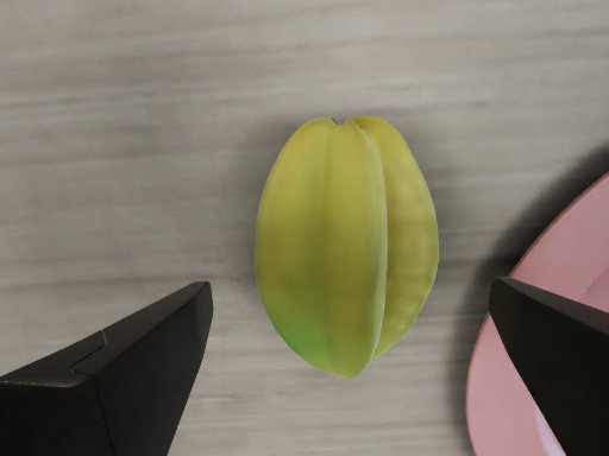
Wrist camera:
Operator: which one is more distant the surface at (239,453) or the surface at (531,309)
Robot: the surface at (239,453)
Operator: I want to know how far the starfruit at (326,225) is from the camera. Round it.
Robot: 4 inches
Operator: the depth at the surface at (155,126)? Round it.
Robot: 6 inches
Operator: How far from the surface at (531,309) is the surface at (444,150)? Round it.
Robot: 3 inches
